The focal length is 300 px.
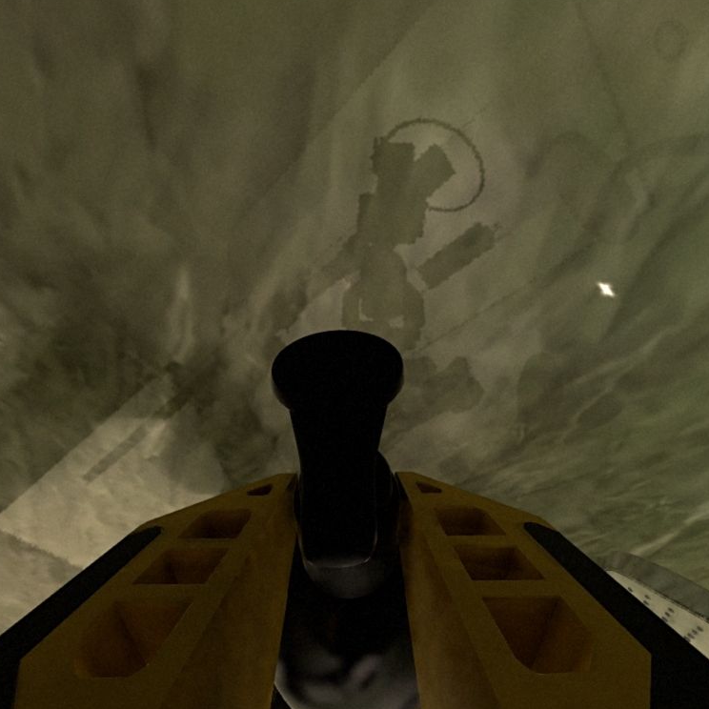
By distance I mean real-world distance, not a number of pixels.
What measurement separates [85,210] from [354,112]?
226mm

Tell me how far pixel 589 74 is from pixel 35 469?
75.0cm

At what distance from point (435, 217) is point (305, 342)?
0.198m

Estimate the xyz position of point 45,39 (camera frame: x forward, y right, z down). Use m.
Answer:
(0.191, -0.196, -0.200)

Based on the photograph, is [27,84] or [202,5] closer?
[202,5]

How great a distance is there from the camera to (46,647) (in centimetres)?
3.6

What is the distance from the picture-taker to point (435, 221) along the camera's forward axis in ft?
0.728

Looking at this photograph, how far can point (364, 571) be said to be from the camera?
7.4 cm

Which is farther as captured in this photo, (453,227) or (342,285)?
(342,285)

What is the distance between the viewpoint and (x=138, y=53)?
19.0 cm

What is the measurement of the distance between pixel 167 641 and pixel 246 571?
0.049ft

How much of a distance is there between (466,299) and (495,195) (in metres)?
0.076

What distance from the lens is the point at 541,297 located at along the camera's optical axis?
0.242 m

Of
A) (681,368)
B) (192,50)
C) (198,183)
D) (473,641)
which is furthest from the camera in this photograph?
(681,368)

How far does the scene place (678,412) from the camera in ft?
0.931

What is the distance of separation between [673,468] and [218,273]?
0.490m

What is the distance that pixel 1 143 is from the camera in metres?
0.225

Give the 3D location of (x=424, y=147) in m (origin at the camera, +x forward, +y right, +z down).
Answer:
(0.199, 0.046, -0.136)

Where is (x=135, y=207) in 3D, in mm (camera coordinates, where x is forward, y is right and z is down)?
(239, -173, -117)

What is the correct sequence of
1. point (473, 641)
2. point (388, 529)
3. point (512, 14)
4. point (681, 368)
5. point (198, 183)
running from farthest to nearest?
point (681, 368)
point (198, 183)
point (512, 14)
point (388, 529)
point (473, 641)

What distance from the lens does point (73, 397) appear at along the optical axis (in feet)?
1.192

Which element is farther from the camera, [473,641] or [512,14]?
[512,14]

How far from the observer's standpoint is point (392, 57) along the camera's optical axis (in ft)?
0.585
